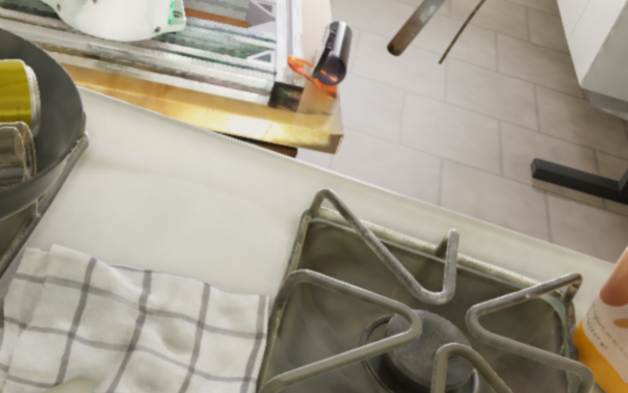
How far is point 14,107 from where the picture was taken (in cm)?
53.8

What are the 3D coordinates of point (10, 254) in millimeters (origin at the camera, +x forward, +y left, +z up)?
(546, 199, -38)

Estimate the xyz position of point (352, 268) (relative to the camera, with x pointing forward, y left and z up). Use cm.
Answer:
(65.9, -2.9, -5.5)

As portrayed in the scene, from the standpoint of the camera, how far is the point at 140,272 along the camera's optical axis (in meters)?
0.56

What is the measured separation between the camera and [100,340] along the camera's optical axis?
51.0 cm

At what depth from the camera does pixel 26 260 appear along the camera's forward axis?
530 millimetres

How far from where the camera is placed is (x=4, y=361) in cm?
48.0

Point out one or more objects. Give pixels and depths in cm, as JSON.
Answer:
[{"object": "grate", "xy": [574, 282], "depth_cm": 64.3}]

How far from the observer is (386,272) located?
2.181 ft

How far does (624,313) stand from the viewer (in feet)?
1.94

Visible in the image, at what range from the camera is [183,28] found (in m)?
1.10

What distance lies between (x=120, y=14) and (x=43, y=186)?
554 mm

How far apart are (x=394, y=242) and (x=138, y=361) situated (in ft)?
0.81

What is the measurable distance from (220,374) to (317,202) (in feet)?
0.60
